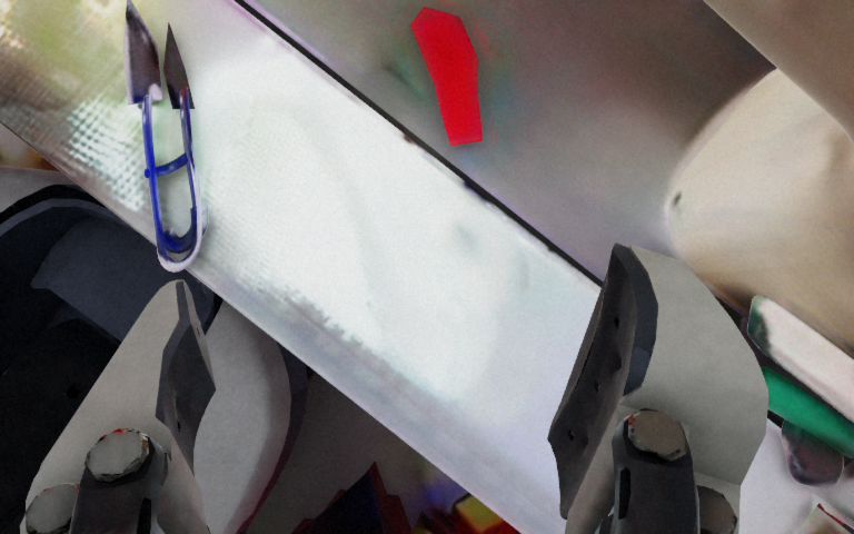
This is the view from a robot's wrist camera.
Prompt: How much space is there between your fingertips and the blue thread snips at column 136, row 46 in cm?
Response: I estimate 21.6 centimetres.

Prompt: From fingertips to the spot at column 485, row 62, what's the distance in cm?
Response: That's about 17.9 centimetres.

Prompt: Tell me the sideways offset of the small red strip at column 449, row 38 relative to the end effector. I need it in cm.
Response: Best guess: 2.3 centimetres right.

